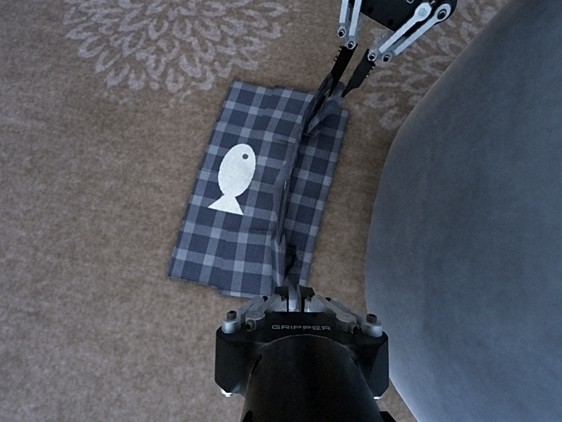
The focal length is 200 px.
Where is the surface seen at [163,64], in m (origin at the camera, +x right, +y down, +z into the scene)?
(-0.207, -0.258, 0.346)

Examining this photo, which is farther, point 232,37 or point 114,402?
point 232,37

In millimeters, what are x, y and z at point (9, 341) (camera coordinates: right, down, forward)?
(-377, 180, 273)

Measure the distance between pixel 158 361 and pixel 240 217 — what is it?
0.223 metres

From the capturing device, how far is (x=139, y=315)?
27.7cm

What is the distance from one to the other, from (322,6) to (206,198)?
412 millimetres

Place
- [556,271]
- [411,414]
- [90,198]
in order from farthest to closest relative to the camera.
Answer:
[90,198]
[411,414]
[556,271]

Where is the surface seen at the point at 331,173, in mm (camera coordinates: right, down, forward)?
(79, -58, 304)

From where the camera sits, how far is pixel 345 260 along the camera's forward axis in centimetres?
28.7

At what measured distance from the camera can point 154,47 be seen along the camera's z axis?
35.2cm

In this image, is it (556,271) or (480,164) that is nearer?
(556,271)

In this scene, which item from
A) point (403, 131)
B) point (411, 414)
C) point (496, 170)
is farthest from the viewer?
point (411, 414)

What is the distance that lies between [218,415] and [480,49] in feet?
1.488

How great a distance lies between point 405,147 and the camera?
196mm

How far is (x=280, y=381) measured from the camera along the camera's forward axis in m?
0.061

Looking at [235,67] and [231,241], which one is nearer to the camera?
[231,241]

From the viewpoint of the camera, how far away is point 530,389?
0.243 ft

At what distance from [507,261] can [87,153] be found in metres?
0.487

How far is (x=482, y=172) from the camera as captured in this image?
104 mm

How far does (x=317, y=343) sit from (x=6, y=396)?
18.28 inches

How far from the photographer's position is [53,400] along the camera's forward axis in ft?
0.854

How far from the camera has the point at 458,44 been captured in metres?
0.348

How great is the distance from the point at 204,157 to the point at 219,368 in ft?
0.915
